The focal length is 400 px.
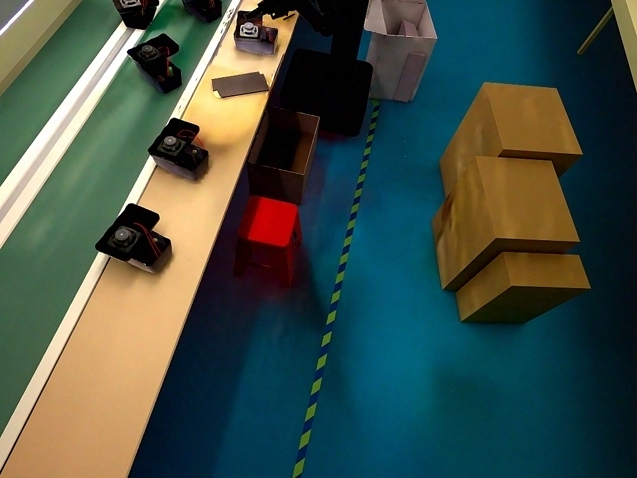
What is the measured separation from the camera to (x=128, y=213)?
163.7 cm

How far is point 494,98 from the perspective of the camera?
2342mm

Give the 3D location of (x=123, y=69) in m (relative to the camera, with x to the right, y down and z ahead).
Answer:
(-1.057, -0.919, 2.159)

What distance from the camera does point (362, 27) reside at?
244.3 centimetres

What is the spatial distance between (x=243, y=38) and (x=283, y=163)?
79.2 centimetres

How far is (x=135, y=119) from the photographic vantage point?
200.4 centimetres

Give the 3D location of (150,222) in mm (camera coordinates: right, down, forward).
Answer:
(-688, -67, 1629)

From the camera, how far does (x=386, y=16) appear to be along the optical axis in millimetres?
3109

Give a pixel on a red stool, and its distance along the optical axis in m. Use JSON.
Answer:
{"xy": [264, 221], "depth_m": 2.138}

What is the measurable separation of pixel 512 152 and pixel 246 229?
1508mm

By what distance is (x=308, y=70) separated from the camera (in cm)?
292.7

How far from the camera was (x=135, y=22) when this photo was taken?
225.8 cm

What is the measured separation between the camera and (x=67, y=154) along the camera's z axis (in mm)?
1863

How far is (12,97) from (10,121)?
16.2 centimetres

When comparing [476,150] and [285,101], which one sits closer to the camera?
[476,150]

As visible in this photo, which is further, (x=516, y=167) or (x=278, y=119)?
(x=278, y=119)

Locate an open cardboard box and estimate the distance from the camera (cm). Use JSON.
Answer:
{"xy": [264, 183], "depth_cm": 260.2}

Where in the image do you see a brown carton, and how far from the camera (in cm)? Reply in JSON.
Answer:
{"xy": [499, 108], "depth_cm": 230.6}

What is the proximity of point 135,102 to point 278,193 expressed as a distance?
100.1cm

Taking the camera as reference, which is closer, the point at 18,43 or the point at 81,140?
the point at 18,43
